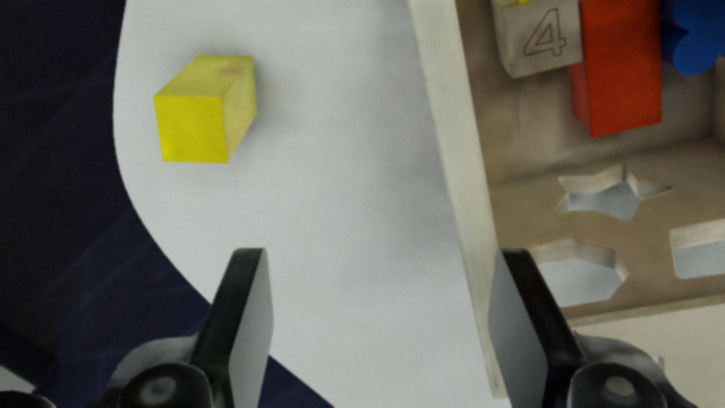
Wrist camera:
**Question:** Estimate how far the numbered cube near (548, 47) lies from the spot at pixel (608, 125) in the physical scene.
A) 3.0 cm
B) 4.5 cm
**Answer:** B)

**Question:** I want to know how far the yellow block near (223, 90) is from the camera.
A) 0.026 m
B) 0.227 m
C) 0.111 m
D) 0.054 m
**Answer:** B)

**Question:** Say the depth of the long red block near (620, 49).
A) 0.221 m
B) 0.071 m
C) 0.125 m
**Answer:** A)

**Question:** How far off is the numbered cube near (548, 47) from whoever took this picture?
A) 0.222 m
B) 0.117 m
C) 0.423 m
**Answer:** A)

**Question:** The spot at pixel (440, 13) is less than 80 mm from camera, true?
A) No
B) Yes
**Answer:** A)

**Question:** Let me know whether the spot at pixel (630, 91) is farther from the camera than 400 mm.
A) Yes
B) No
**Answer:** B)

